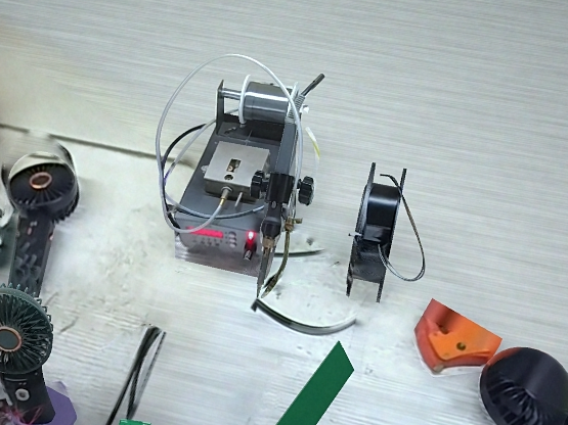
[INFO] sensor-to-spot at pixel (191, 188) distance (cm): 89.5
[INFO] the spot at pixel (29, 339)/the black handheld fan @ (37, 177) farther from lens: black handheld fan @ (37, 177)
[INFO] the spot at pixel (241, 200) distance to camera (cm): 88.3
[INFO] the circuit board strip @ (314, 405) camera distance (cm): 57.3
